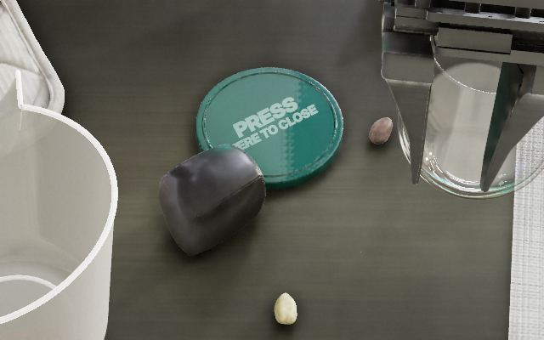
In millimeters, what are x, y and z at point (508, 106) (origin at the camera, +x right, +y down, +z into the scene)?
(103, -28, 573)

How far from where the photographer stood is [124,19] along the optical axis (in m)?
0.846

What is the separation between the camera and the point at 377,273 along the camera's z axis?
28.99 inches

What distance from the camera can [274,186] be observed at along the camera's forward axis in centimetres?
76.6

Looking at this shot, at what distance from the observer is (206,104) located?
797mm

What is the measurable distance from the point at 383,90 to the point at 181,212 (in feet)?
0.560

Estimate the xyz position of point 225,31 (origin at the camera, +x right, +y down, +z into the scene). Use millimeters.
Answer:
(-30, -88, 840)

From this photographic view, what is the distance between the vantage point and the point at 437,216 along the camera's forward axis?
759mm

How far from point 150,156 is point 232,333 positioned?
0.423 ft

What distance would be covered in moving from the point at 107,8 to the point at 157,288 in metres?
0.214

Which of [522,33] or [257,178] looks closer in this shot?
[522,33]

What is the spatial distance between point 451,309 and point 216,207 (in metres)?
0.141

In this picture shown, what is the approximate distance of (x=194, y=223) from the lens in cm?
71.1

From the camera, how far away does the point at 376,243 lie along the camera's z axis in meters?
0.748

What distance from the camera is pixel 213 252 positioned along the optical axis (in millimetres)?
743

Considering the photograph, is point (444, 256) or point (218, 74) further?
point (218, 74)

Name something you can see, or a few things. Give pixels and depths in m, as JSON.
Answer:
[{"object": "skinned almond", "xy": [287, 312], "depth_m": 0.711}, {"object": "green disc", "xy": [268, 121], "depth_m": 0.789}, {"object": "dark rounded block", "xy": [190, 200], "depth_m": 0.711}]

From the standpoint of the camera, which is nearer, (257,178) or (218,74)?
(257,178)
